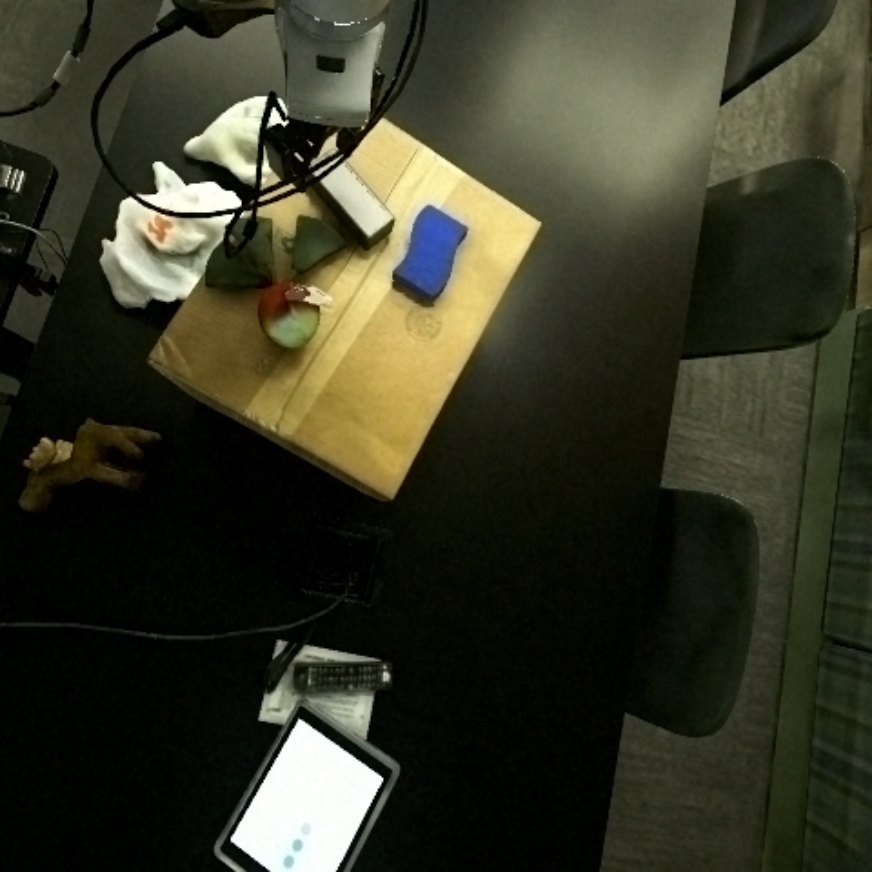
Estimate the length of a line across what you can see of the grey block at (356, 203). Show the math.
Actual size ≈ 5.6 cm
Edges: (339, 219), (372, 191)
Size in the image = √((372 - 339)² + (219 - 191)²) = 43 px
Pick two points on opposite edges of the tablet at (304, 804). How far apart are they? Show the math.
Actual size ≈ 19.9 cm
Edges: (254, 775), (364, 839)
Size in the image = √((364 - 254)² + (839 - 775)²) = 127 px
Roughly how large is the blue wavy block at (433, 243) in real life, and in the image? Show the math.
Actual size ≈ 11.5 cm
Edges: (413, 292), (446, 214)
Size in the image = √((446 - 413)² + (292 - 214)²) = 85 px
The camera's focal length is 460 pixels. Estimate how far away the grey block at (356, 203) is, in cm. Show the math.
Distance from the camera = focal length · actual size / size in the image = 460 · 5.6 / 43 = 59.9 cm
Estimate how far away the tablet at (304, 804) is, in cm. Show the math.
Distance from the camera = focal length · actual size / size in the image = 460 · 19.9 / 127 = 72.1 cm
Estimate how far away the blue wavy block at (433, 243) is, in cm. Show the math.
Distance from the camera = focal length · actual size / size in the image = 460 · 11.5 / 85 = 62.2 cm
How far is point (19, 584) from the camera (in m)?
0.751
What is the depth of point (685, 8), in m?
1.098
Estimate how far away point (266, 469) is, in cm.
83.2
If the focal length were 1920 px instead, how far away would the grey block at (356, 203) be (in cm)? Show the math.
Distance from the camera = focal length · actual size / size in the image = 1920 · 5.6 / 43 = 250.0 cm
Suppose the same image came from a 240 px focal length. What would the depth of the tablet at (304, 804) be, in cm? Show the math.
Distance from the camera = focal length · actual size / size in the image = 240 · 19.9 / 127 = 37.6 cm
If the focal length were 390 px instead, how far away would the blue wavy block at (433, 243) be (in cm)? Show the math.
Distance from the camera = focal length · actual size / size in the image = 390 · 11.5 / 85 = 52.8 cm
